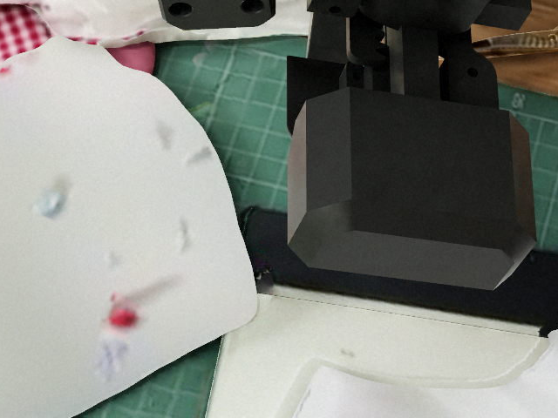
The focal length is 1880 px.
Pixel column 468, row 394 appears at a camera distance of 0.592 metres.
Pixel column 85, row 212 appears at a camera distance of 0.628 metres.
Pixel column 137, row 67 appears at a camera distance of 0.656 metres.
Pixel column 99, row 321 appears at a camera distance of 0.611 metres.
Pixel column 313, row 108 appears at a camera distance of 0.484 metres.
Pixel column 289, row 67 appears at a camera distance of 0.518 metres.
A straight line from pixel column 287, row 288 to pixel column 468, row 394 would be 0.070 metres long.
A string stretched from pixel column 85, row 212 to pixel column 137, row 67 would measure 0.060 metres.
